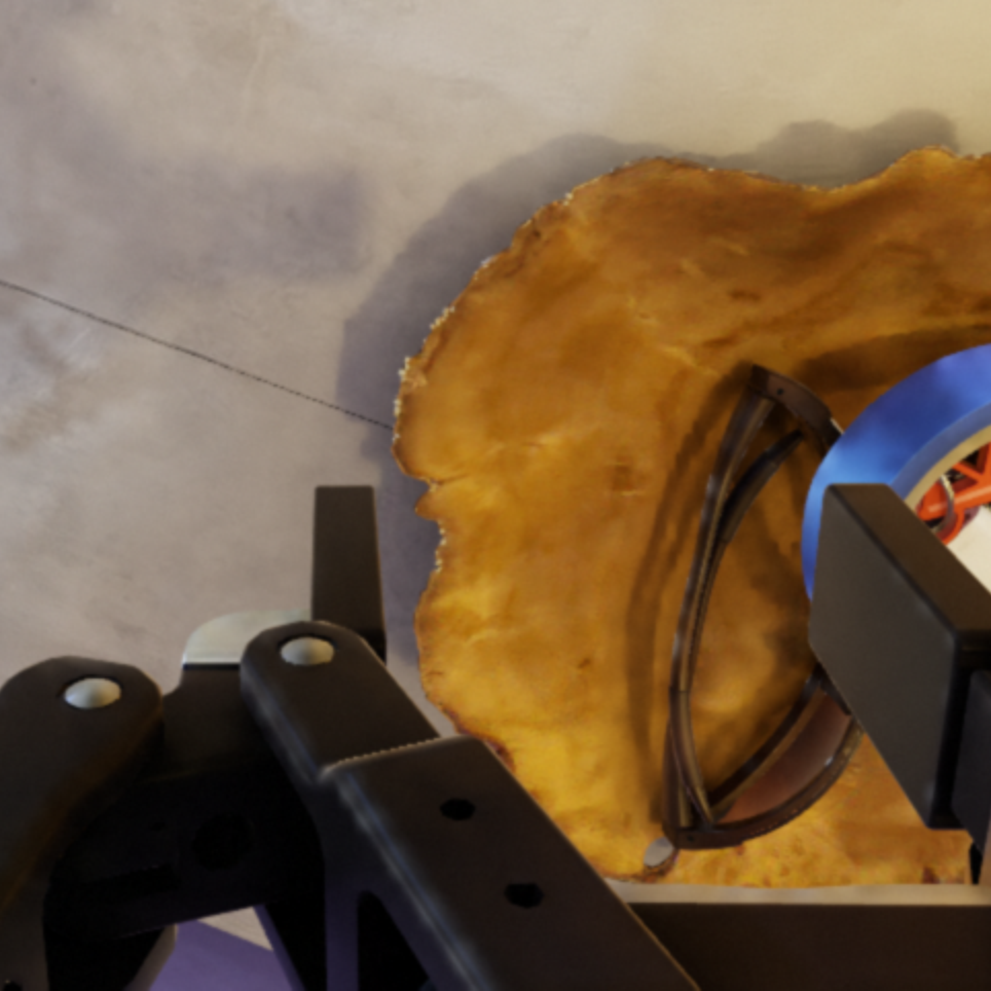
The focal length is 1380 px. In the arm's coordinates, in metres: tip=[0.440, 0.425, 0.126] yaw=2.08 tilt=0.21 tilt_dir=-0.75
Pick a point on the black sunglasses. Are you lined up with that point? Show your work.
Black sunglasses: pixel (794, 780)
Where the gripper would land: (613, 171)
Offset right in the image ≈ 0.060 m
Offset up in the image ≈ -0.169 m
Image right, in the arm's axes = (cos(yaw), sin(yaw)) = (cos(2.08), sin(2.08)) = (-0.487, 0.873)
Image up, in the arm's axes = (-sin(yaw), cos(yaw)) = (-0.873, -0.487)
Move = offset right × image right + offset up × image up = 0.060 × (-0.487, 0.873) + (-0.169) × (-0.873, -0.487) = (0.118, 0.135) m
Target = tip + move = (0.440, 0.425) + (0.118, 0.135) = (0.558, 0.560) m
Distance to move = √(0.118² + 0.135²) = 0.179 m
Lined up (within 0.02 m)? 0.179 ≥ 0.02, so no
